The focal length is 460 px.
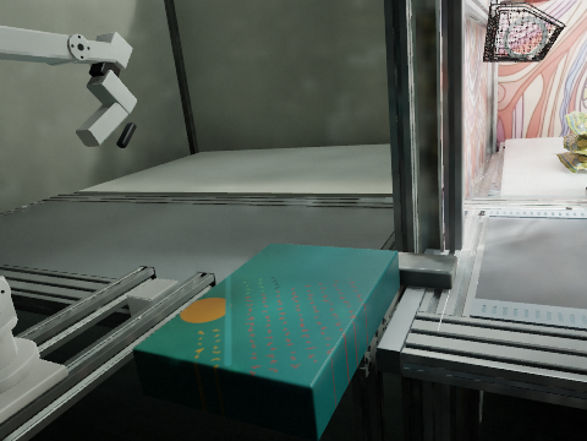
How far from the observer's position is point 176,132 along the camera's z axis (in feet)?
6.738

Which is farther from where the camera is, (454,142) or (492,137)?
(492,137)

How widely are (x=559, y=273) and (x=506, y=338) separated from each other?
0.188m

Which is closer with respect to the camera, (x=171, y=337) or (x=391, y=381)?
(x=171, y=337)

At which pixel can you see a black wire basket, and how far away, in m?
(493, 20), 1.169 m

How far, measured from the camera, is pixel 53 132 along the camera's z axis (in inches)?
59.22

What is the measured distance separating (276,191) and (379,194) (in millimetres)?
276

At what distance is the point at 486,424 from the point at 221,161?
1259 mm

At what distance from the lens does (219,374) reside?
0.399 meters

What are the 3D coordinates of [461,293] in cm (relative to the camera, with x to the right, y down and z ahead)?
(22.0, 9.5, 61.0)

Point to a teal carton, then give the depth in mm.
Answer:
(290,300), 502 mm

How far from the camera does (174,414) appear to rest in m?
1.560

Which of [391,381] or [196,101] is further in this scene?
[196,101]

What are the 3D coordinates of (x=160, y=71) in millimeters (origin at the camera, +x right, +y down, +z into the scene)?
(-563, -630, 1950)

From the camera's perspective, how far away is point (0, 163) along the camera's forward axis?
1.352 meters

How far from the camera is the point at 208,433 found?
146.1cm

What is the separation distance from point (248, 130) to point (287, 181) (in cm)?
77.6

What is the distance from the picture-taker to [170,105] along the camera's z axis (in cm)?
201.2

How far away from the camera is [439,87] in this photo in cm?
64.7
